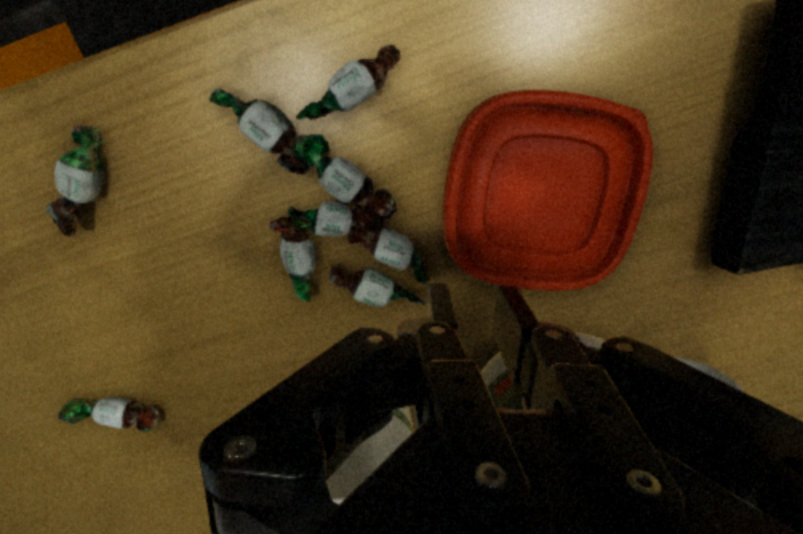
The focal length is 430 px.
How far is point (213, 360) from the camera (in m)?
0.291
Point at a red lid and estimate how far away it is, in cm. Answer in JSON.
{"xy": [551, 154], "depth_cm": 23.8}
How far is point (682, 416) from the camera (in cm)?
10.6
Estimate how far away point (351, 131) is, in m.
0.241
